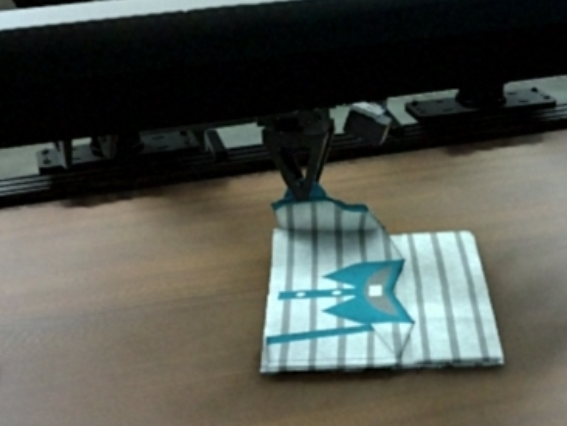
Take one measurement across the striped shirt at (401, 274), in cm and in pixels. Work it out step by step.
Real size: about 21.7 cm
Opposite edges: (271, 278), (483, 272)
Size in pixels = sqrt((483 - 271)^2 + (278 - 272)^2) = 212 px
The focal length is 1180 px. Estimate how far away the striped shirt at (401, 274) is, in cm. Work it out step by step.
Distance = focal length * real size / size in pixels = 1180 * 21.7 / 212 = 120.8 cm
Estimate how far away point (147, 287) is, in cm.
122.7
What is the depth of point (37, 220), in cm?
140.7
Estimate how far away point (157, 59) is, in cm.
54.2
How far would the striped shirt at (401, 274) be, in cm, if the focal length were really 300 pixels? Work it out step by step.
Distance = focal length * real size / size in pixels = 300 * 21.7 / 212 = 30.7 cm
